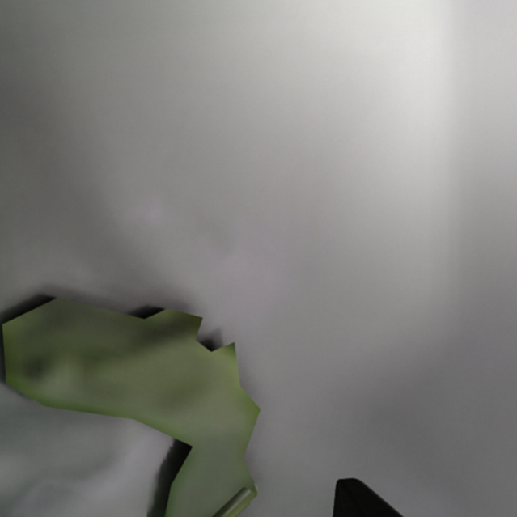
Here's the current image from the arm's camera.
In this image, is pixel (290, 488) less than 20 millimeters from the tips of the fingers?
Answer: no
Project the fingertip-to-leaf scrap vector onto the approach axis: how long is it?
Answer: 26 millimeters
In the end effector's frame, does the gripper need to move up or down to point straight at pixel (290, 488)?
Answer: down
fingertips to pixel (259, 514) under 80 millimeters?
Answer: yes
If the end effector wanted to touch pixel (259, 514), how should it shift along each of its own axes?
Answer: 20 millimeters to the right / 33 millimeters down / 34 millimeters forward
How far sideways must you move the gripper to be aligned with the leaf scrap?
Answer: 5 millimeters to the right
